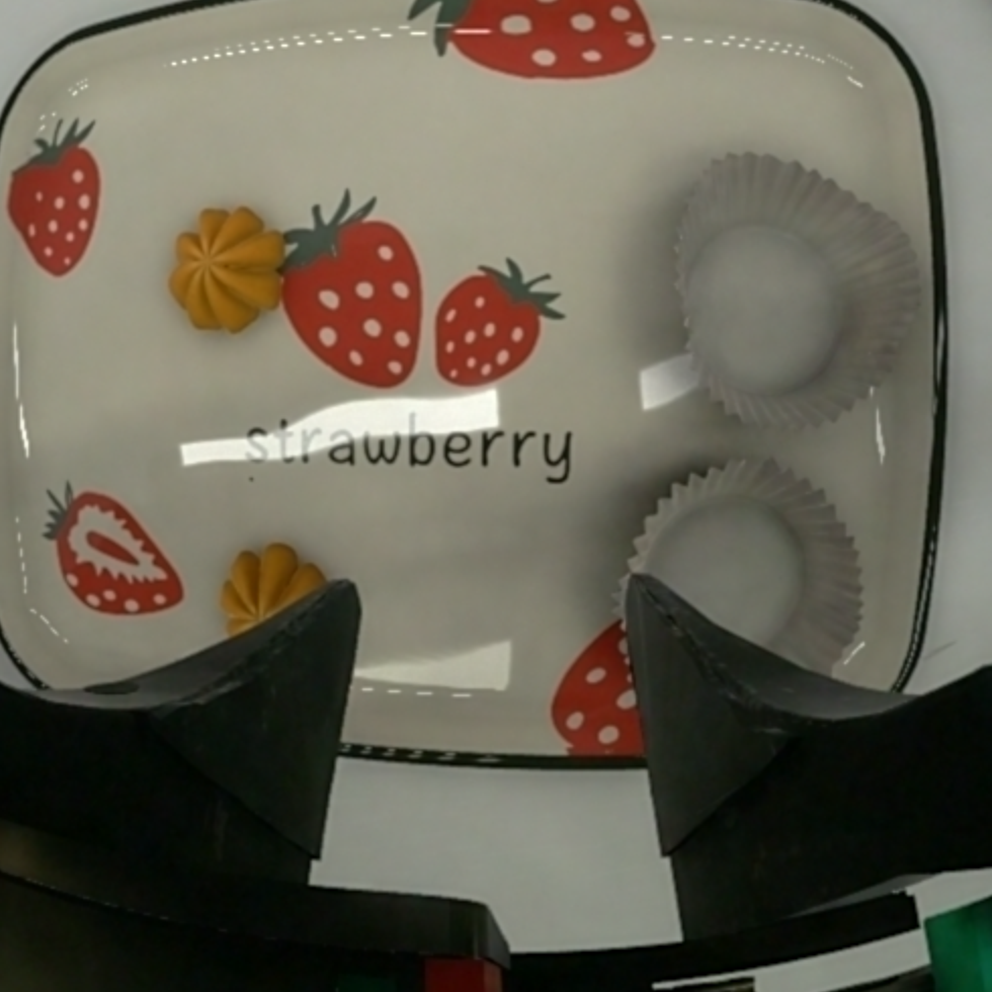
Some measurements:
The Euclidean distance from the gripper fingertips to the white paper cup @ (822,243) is 5.9 in.
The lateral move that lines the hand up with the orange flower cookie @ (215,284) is 3.5 in left.
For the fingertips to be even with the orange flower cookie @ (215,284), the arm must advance 3.7 in.
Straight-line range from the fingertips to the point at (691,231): 4.5 in.
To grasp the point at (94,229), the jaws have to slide left.
